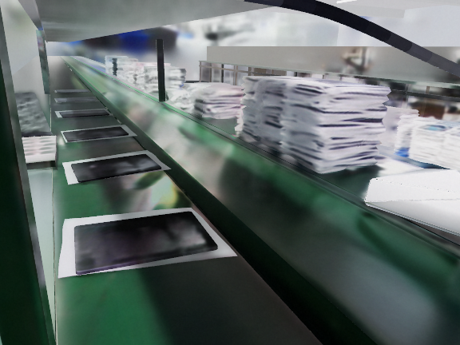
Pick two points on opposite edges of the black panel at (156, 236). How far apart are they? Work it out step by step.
Physical size ≈ 23.2 cm
Edge pixels: (75, 250), (205, 229)
Size in pixels = sqrt((205 - 75)^2 + (250 - 229)^2) = 132 px
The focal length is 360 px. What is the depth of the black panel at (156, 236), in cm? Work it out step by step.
Distance = focal length * physical size / size in pixels = 360 * 23.2 / 132 = 63.3 cm
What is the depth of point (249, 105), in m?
1.35
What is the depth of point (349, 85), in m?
1.04
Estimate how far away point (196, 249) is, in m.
0.61
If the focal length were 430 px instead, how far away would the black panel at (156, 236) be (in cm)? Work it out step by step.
Distance = focal length * physical size / size in pixels = 430 * 23.2 / 132 = 75.6 cm
